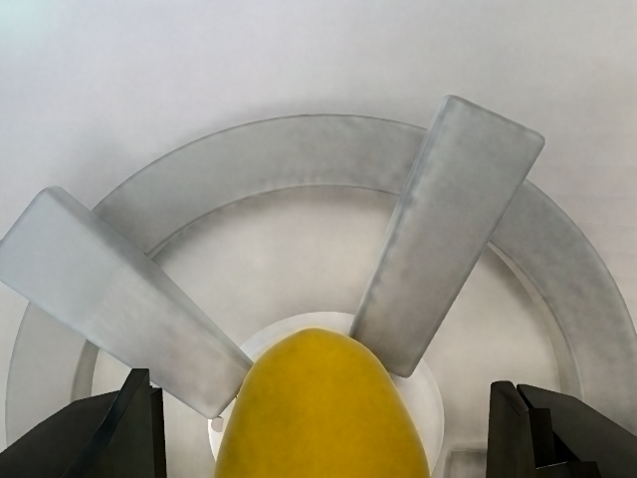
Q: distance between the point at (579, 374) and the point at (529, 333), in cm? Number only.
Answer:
1.3
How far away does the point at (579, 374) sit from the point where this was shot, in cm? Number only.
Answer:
12.5
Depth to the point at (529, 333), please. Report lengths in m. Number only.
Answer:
0.134
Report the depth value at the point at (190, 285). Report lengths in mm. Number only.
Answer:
132
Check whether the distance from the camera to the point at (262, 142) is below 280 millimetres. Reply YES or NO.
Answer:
YES.
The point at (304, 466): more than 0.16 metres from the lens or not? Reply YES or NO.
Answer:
NO.
